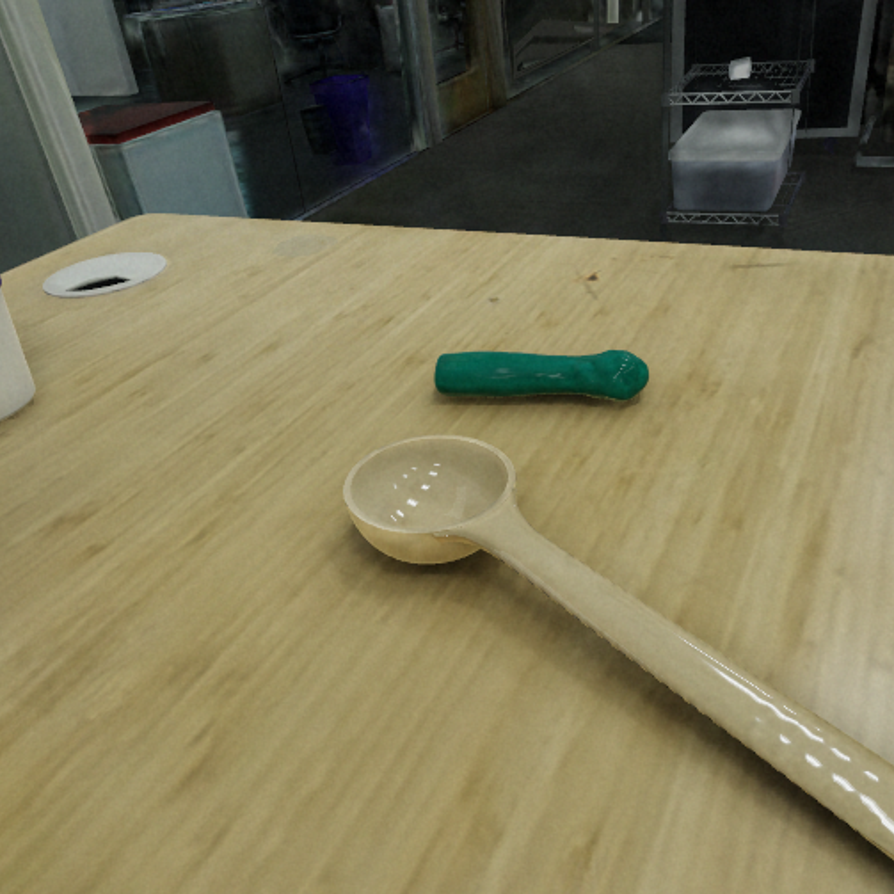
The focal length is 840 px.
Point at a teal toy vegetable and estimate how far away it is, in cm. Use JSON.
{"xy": [583, 372], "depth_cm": 39.8}
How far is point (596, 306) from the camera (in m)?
0.502
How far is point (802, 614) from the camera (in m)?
0.279
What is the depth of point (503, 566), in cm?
31.4
